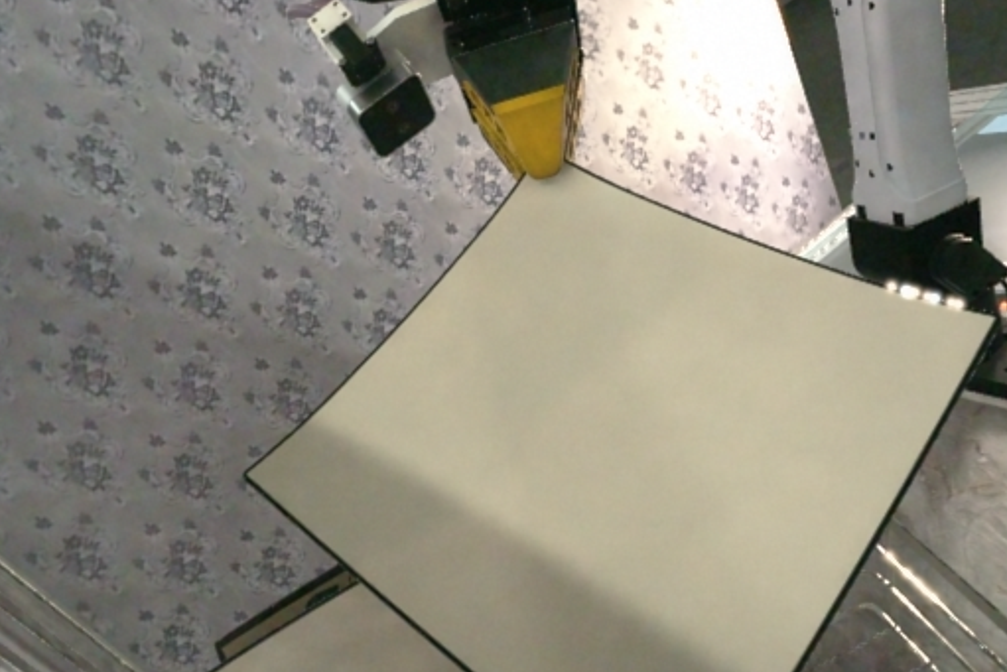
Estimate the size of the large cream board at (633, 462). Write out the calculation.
Real span: about 21.4 cm
Edges: (461, 669), (805, 258)
Span in the image = sqrt((805 - 461)^2 + (669 - 258)^2) = 536 px
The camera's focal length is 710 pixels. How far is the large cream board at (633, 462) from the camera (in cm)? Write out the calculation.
Depth = focal length * real span / span in the image = 710 * 21.4 / 536 = 28.3 cm
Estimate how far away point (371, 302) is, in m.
0.709
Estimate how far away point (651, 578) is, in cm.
25.5
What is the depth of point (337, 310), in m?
0.696
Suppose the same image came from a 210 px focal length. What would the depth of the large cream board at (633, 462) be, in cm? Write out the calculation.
Depth = focal length * real span / span in the image = 210 * 21.4 / 536 = 8.4 cm
